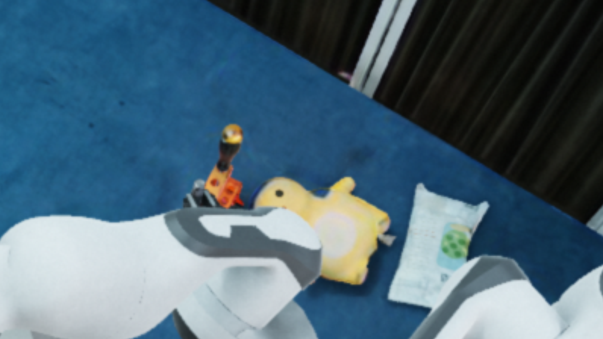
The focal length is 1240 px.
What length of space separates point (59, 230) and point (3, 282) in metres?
0.061

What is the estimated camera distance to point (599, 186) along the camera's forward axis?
2.135 meters

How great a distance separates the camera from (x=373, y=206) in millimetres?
1865

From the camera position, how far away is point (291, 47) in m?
2.229

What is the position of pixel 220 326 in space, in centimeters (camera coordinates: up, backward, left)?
(-16.6, -131.9, 8.6)

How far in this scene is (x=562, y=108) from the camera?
2016 mm

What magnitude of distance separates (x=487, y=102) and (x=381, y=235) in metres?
0.359

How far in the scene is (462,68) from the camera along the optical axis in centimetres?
205.2

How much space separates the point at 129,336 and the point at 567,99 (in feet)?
3.512

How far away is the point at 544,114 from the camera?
2049mm

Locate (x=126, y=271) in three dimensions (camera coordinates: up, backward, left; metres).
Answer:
(-0.089, -1.084, 0.152)

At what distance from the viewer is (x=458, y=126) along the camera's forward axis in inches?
85.82

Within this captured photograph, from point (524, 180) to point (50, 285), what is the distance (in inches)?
52.66

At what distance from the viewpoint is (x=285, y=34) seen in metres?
2.210
